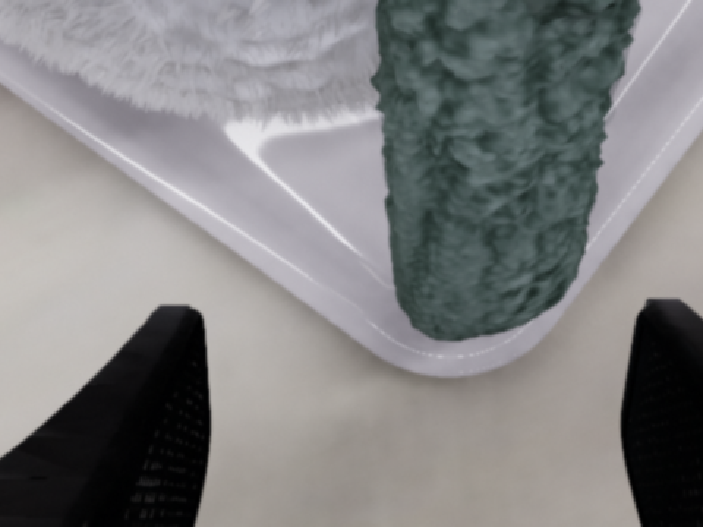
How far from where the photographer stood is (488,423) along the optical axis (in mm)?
261

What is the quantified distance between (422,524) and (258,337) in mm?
66

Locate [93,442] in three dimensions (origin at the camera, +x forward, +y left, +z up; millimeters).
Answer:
(100, 26, -18)

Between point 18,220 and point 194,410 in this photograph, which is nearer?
point 194,410

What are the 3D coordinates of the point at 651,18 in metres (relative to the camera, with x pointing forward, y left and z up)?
(0.246, -0.075, 0.062)

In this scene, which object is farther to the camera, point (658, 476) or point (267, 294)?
point (267, 294)

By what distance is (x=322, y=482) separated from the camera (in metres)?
0.264

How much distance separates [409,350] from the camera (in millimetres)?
244

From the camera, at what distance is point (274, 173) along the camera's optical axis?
9.96 inches

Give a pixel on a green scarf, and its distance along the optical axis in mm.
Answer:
(482, 70), 123 mm

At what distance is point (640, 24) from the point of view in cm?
24.7

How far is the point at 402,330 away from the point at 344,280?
0.019 meters

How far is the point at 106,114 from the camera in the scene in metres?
0.247

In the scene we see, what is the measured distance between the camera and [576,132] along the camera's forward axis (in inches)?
5.36

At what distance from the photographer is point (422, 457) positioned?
26.2 centimetres

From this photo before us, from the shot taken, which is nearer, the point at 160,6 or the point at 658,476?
the point at 658,476

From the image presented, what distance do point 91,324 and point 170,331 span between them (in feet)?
0.489

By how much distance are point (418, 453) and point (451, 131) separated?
14.7 cm
